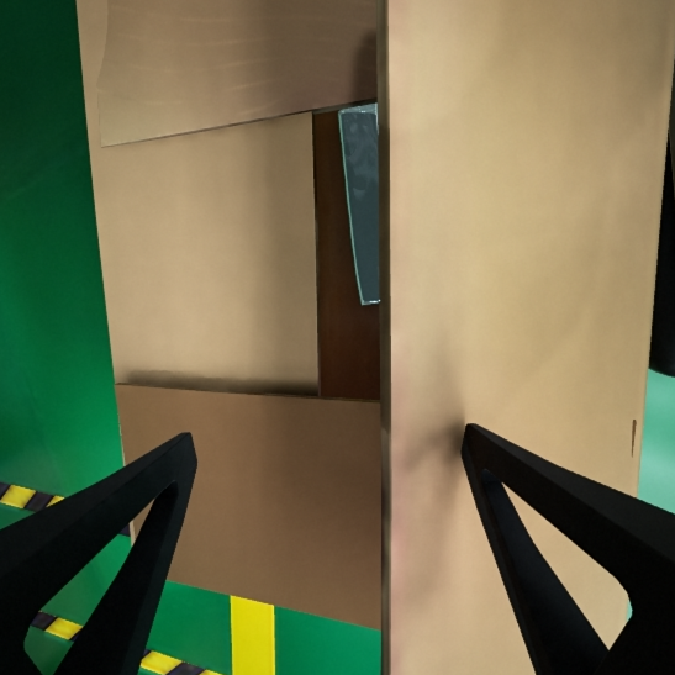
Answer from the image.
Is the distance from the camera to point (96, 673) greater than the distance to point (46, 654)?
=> no
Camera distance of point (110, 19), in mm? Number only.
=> 254
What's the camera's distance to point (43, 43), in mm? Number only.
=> 671
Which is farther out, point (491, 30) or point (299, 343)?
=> point (299, 343)
